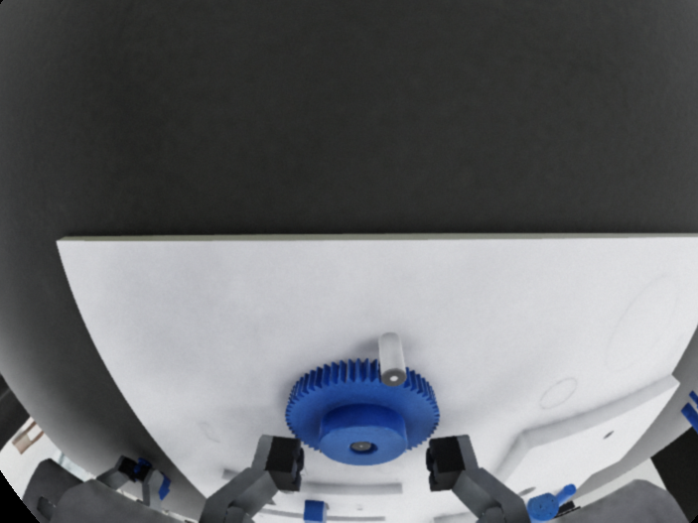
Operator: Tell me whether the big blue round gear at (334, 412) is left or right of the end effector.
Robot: left
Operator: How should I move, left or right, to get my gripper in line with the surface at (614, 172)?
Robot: right
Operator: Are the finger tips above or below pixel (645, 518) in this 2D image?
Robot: above
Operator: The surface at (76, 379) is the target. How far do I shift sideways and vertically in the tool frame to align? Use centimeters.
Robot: 21.5 cm left; 3.5 cm down
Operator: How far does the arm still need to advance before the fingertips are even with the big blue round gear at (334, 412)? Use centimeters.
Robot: about 0.6 cm
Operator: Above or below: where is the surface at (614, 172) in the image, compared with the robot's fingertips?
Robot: above
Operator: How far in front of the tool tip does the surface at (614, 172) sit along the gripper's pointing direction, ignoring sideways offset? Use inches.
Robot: about 0.9 in
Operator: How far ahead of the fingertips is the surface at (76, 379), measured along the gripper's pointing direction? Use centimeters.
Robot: about 2.3 cm
